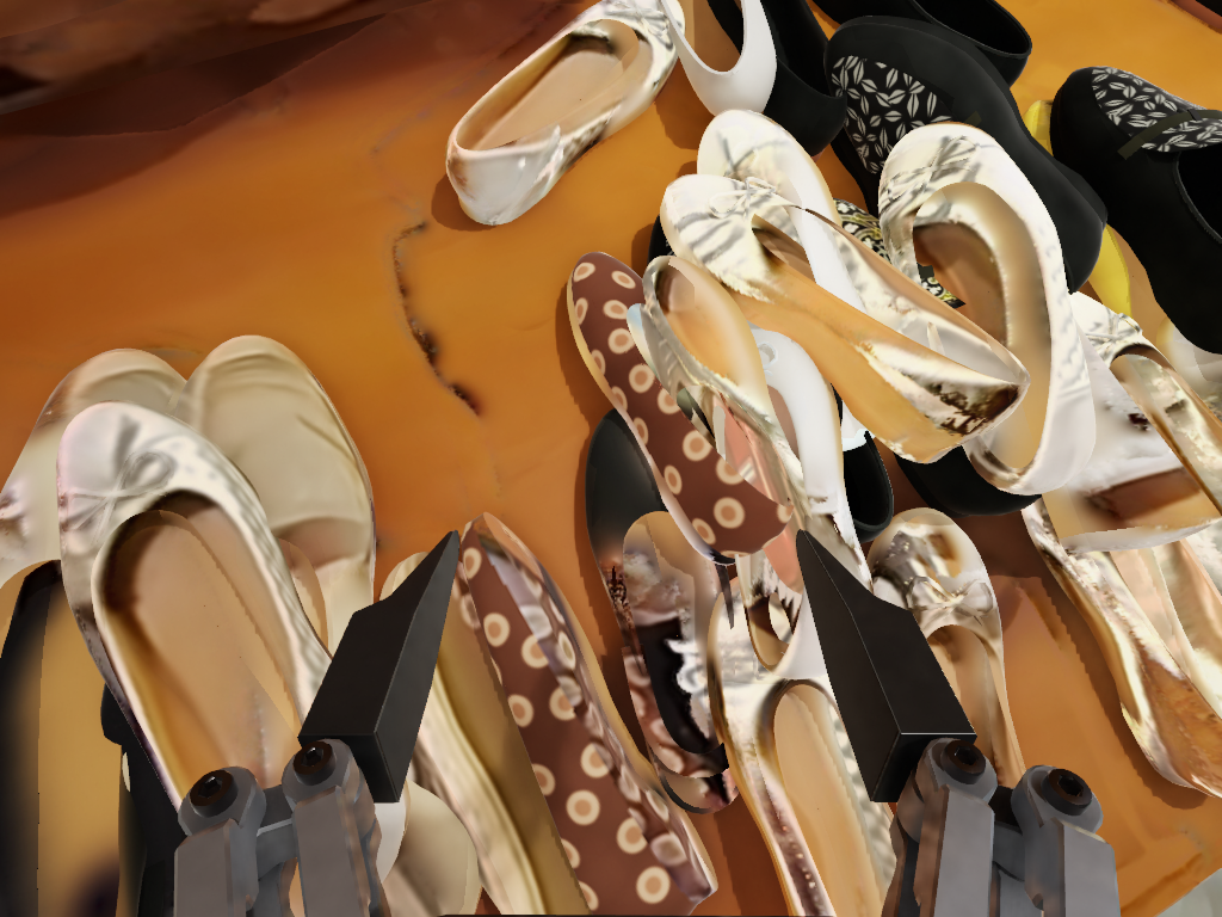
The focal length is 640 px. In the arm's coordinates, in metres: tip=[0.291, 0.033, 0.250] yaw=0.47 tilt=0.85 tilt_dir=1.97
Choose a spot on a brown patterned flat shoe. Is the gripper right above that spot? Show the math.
Brown patterned flat shoe: pixel (562, 679)
Spot straight below the gripper: (587, 584)
Offset right in the picture ≈ -0.014 m
Offset up in the picture ≈ -0.049 m
Picture right, in the arm's axes = (cos(yaw), sin(yaw)) = (cos(0.47), sin(0.47)) = (0.892, 0.453)
Picture up, in the arm's axes = (-sin(yaw), cos(yaw)) = (-0.453, 0.892)
Move = offset right · picture right + offset up · picture up = -0.014 · (0.892, 0.453) + (-0.049) · (-0.453, 0.892) = (0.010, -0.050) m
New position = tip + move = (0.291, 0.033) + (0.010, -0.050) = (0.301, -0.017) m
Length of the move = √(0.010² + (-0.050)²) = 0.051 m
Lined up (within 0.02 m)? 0.051 ≥ 0.02, so no
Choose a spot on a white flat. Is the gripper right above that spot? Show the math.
White flat: pixel (539, 118)
Spot straight below the gripper: (587, 584)
Offset right in the picture ≈ -0.037 m
Offset up in the picture ≈ 0.320 m
Picture right, in the arm's axes = (cos(yaw), sin(yaw)) = (cos(0.47), sin(0.47)) = (0.892, 0.453)
Picture up, in the arm's axes = (-sin(yaw), cos(yaw)) = (-0.453, 0.892)
Move = offset right · picture right + offset up · picture up = -0.037 · (0.892, 0.453) + 0.320 · (-0.453, 0.892) = (-0.178, 0.269) m
New position = tip + move = (0.291, 0.033) + (-0.178, 0.269) = (0.113, 0.302) m
Length of the move = √((-0.178)² + 0.269²) = 0.323 m
Lined up (within 0.02 m)? 0.323 ≥ 0.02, so no
